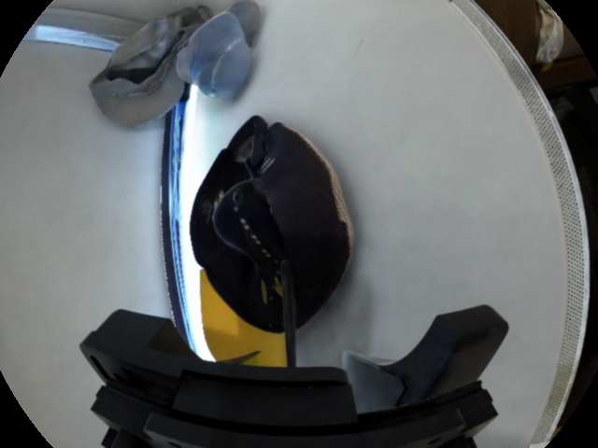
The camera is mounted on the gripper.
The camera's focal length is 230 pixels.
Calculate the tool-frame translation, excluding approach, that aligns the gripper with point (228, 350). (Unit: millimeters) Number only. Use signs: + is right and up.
[-78, -65]
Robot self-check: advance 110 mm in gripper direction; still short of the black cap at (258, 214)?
no
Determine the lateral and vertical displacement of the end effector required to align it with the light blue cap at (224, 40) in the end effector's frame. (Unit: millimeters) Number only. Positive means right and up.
[-99, 287]
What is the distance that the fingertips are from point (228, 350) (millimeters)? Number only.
116
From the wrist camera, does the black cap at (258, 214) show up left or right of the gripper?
left
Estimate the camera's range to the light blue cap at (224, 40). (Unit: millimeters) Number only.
218
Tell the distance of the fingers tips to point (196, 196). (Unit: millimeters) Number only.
209
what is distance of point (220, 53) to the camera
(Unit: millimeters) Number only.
223
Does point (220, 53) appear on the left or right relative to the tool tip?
left
